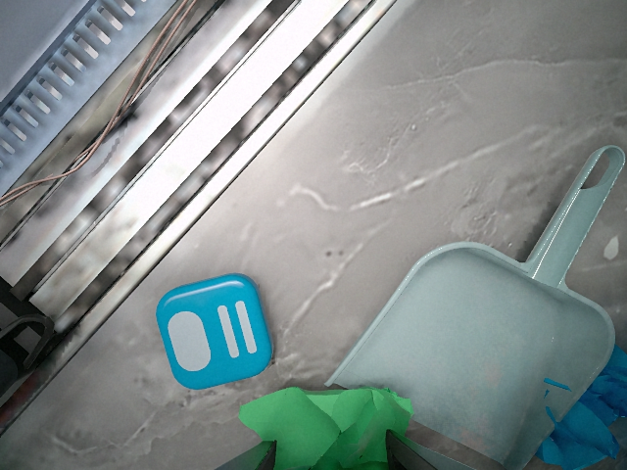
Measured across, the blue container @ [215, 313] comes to 58 mm.
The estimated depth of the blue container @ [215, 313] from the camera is 149 mm.
